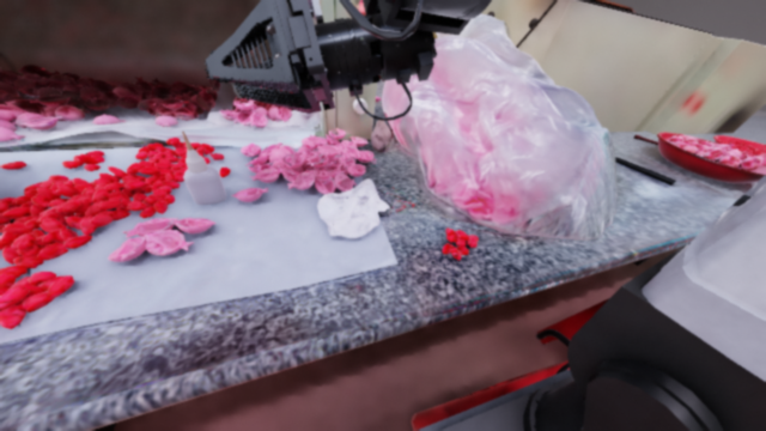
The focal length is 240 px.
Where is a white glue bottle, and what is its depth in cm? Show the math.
Position in the image: (200, 186)
Edge pixels: (185, 145), (214, 203)
Size in pixels = √((214 − 185)² + (203 − 145)²) = 65 px
True size ≈ 7.5 cm
Depth = focal length × true size ÷ size in pixels = 240 × 7.5 ÷ 65 = 27.7 cm
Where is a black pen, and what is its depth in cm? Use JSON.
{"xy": [662, 177], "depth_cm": 55.4}
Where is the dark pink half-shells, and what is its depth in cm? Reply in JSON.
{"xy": [184, 113], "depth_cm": 45.0}
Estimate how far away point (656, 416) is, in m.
0.084
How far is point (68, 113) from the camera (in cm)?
39.0
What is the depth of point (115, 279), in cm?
22.4
